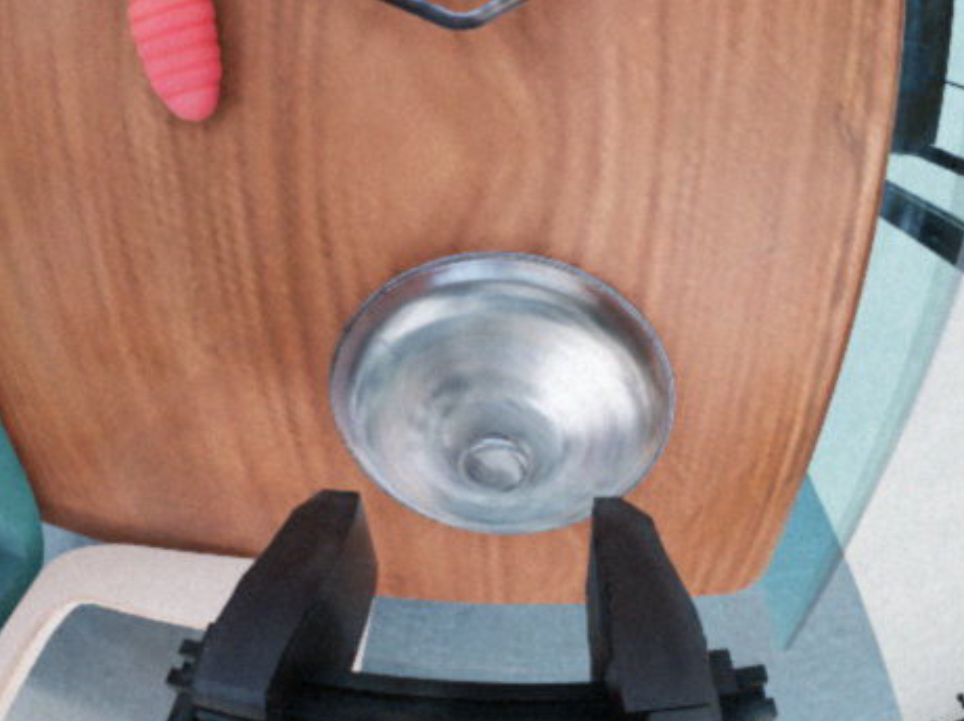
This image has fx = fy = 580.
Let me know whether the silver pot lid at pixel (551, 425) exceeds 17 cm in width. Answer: No.
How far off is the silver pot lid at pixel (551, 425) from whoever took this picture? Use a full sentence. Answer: The distance from the camera to the silver pot lid at pixel (551, 425) comes out to 13.8 cm.
